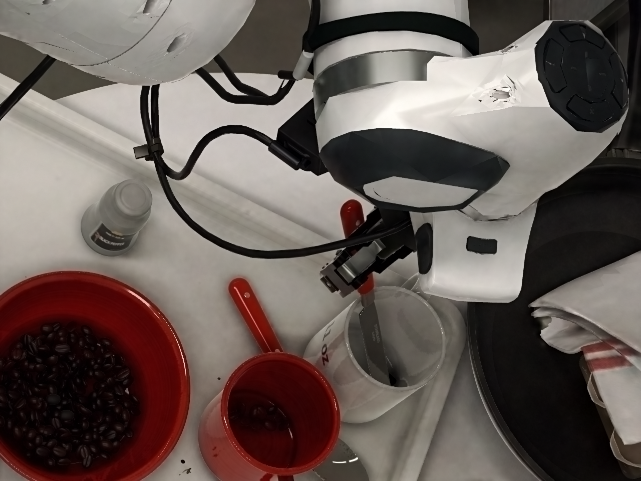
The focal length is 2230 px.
viewer distance to the coffee beans seen at (261, 411) ... 5.5 feet
depth at the red handled utensil seen at (373, 346) ... 5.5 feet
camera-to-pepper shaker seen at (122, 210) distance ... 5.3 feet
farthest of the surface at (604, 125) and the surface at (630, 358) ... the surface at (630, 358)
